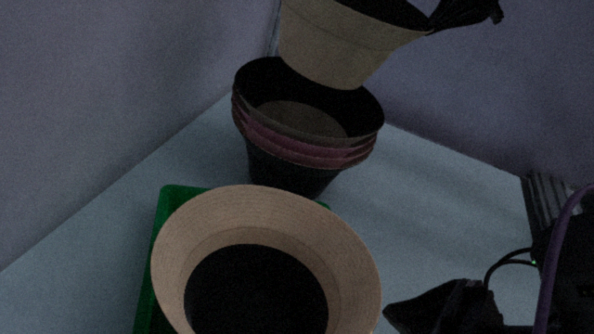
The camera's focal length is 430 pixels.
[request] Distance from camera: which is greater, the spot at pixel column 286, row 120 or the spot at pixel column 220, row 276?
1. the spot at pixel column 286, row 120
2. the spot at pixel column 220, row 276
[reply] 1.
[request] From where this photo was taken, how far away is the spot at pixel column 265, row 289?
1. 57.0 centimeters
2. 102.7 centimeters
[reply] 1.
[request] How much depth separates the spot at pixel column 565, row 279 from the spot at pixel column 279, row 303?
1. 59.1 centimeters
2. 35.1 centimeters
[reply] 2.
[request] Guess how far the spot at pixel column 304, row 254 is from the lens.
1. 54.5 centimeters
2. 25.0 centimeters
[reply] 1.
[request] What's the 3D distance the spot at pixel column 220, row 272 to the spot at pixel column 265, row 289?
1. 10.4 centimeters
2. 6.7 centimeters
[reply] 2.
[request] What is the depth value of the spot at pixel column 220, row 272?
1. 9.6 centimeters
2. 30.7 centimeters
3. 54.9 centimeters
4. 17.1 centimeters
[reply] 3.
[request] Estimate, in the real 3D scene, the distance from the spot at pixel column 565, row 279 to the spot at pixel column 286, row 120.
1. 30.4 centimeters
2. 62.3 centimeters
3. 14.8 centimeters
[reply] 2.
